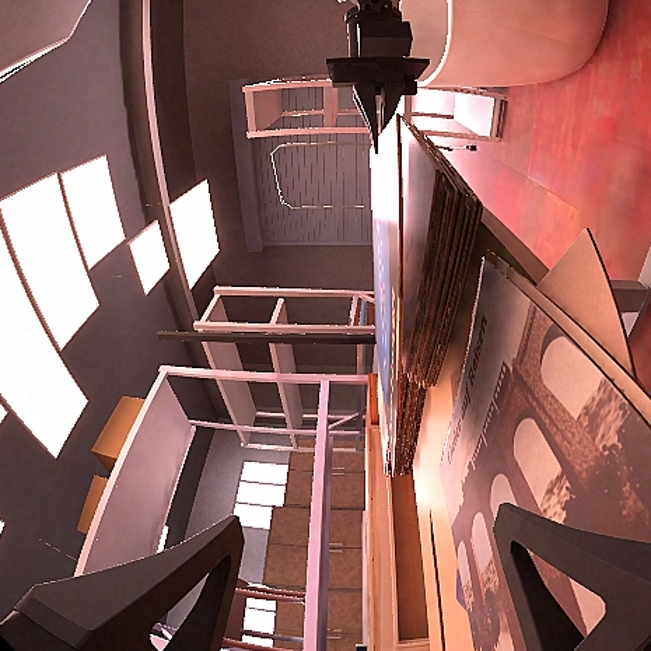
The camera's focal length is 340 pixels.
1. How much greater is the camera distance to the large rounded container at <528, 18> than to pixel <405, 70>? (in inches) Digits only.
10.1
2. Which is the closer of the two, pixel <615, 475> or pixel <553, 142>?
pixel <615, 475>
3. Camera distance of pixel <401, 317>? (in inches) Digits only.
9.1
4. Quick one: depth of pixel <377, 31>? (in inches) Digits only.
7.3
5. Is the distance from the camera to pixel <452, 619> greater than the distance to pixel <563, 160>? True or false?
false
